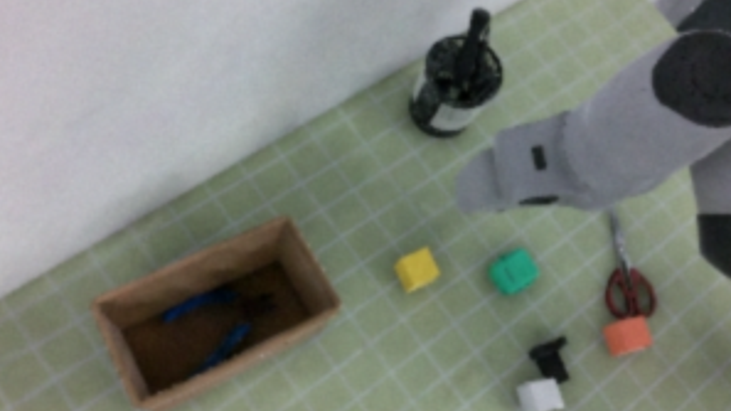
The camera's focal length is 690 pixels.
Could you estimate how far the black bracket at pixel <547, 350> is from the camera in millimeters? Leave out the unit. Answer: 774
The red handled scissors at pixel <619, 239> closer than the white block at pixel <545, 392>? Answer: no
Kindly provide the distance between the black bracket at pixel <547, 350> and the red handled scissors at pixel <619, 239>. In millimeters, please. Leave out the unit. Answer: 181
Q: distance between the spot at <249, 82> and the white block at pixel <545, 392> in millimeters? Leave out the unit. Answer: 447
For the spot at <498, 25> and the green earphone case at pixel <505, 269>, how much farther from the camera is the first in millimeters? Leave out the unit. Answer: 146
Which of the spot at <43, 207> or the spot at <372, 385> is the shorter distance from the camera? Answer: spot at <43, 207>
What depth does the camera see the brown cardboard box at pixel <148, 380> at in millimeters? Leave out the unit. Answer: 688
